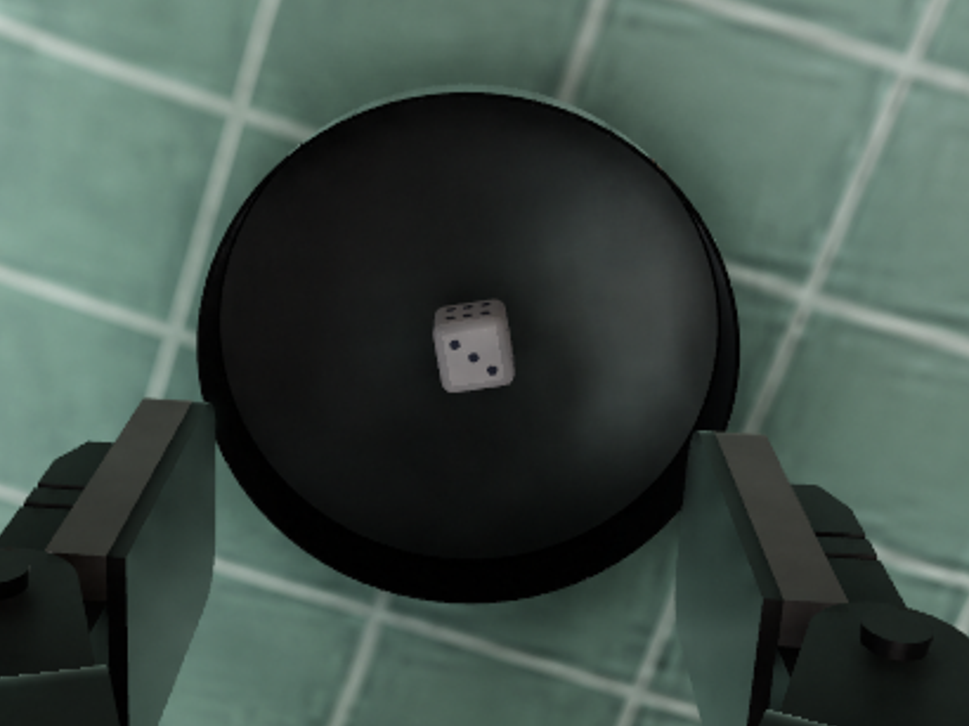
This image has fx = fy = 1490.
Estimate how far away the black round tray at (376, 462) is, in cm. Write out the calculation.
Actual span ~ 8.4 cm
Edges: (281, 160), (654, 534)
Span in the image = sqrt((654 - 281)**2 + (534 - 160)**2) = 528 px
Distance = focal length * actual span / span in the image = 1490 * 8.4 / 528 = 23.7 cm
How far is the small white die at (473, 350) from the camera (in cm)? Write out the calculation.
Actual span ~ 1.4 cm
Edges: (466, 302), (479, 387)
Span in the image = sqrt((479 - 466)**2 + (387 - 302)**2) = 86 px
Distance = focal length * actual span / span in the image = 1490 * 1.4 / 86 = 24.3 cm
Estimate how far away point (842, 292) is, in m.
0.24
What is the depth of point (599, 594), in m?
0.26
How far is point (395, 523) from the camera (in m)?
0.25
